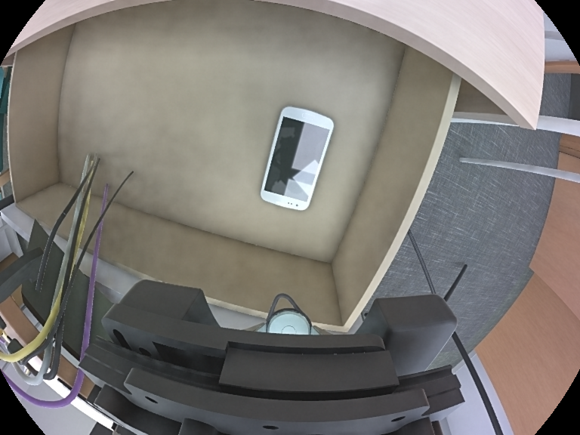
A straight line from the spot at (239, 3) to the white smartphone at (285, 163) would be 23 centimetres long.
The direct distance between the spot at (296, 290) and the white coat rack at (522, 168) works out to 65 centimetres.
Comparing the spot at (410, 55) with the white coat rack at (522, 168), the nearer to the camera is the spot at (410, 55).
